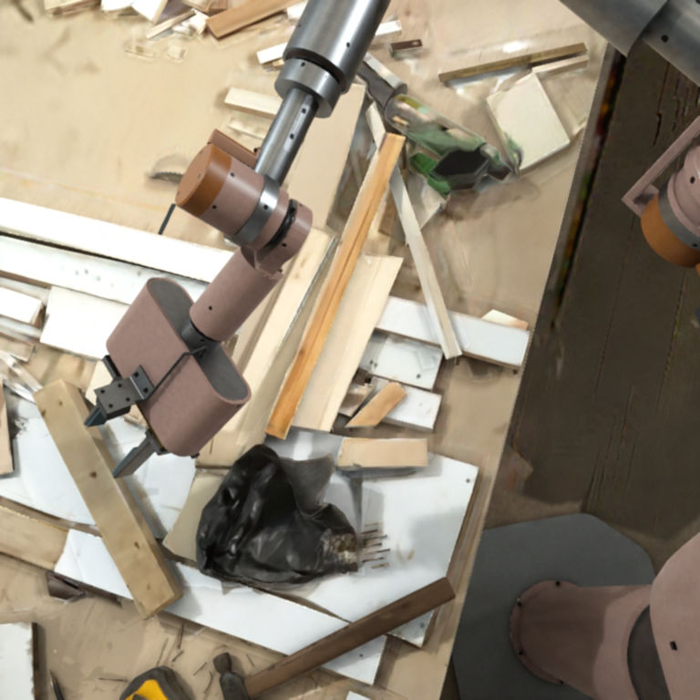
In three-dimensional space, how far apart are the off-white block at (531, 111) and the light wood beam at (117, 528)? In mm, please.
883
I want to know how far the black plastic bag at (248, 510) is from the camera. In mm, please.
873
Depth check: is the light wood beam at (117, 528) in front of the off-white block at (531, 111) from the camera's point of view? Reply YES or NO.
YES.
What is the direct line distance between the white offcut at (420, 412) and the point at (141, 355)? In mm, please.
455
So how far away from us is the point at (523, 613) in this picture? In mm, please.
1478
